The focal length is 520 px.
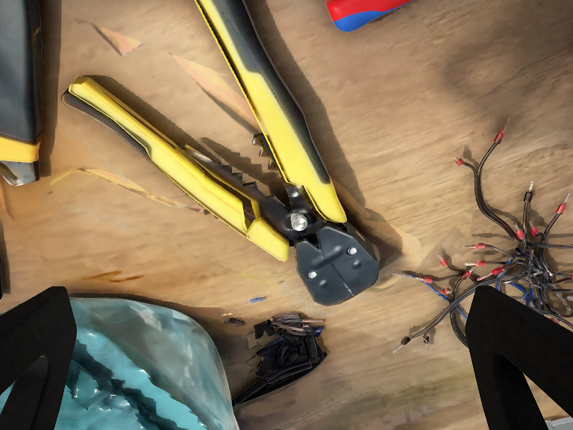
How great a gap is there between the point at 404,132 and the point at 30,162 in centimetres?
20.8

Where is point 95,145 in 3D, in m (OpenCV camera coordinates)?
(-0.107, -0.039, 0.289)

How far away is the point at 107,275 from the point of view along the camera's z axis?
0.34 m

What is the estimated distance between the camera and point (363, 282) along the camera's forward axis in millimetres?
320

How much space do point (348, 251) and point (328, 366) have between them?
0.14m

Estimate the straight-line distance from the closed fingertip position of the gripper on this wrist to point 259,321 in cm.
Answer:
26.4

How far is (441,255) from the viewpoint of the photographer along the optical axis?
350mm

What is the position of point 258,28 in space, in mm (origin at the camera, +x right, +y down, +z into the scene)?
(-14, -93, 259)

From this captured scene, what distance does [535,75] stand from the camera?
0.28 m

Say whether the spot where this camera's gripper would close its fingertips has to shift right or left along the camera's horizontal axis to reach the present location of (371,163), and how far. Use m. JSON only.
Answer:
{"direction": "right", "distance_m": 0.053}

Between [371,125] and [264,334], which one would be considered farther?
[264,334]

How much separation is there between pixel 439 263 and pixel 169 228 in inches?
7.17

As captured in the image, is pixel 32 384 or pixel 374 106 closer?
pixel 32 384

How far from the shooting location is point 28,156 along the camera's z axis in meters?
0.28

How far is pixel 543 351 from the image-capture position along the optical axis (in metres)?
0.09

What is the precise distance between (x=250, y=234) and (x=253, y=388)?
161 mm

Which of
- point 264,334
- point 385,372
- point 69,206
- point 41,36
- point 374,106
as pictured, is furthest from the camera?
point 385,372

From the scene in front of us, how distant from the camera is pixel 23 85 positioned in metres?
0.25

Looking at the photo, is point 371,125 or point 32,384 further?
point 371,125

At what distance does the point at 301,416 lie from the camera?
1.441ft

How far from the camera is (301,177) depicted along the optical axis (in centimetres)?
28.5

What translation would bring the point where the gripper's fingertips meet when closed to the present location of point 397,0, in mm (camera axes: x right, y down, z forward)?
(53, -118, 119)

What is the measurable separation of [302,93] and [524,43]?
120 mm

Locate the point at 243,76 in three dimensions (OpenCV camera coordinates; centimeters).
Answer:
(-2.1, -6.8, 25.5)

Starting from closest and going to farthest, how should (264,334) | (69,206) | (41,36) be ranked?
(41,36) < (69,206) < (264,334)

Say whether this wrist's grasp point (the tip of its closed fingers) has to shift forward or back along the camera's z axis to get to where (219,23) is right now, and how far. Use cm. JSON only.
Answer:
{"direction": "forward", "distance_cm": 12.5}

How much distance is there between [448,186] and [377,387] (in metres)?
0.19
